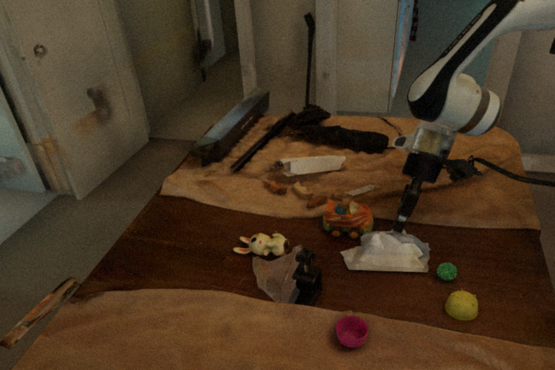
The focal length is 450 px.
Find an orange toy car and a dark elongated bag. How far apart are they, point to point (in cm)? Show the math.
Orange toy car: at (342, 218), depth ≈ 109.2 cm
Dark elongated bag: at (345, 136), depth ≈ 140.2 cm
Gap across the image ≈ 27.3 cm
Depth gap = 140.2 - 109.2 = 31.0 cm
Total distance = √(gap across the image² + depth gap²) = √(27.3² + 31.0²) = 41.3 cm
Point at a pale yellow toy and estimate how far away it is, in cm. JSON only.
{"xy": [282, 244], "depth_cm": 104.1}
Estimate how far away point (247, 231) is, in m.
1.169
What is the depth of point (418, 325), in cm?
86.8
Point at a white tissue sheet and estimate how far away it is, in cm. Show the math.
Pixel: (408, 248)
Opposite edges: (350, 248), (429, 251)
Size in pixels = √((429 - 350)² + (251 - 248)²) = 79 px
True size ≈ 17.2 cm
Distance = focal length × true size / size in pixels = 450 × 17.2 / 79 = 98.0 cm
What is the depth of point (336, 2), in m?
2.425
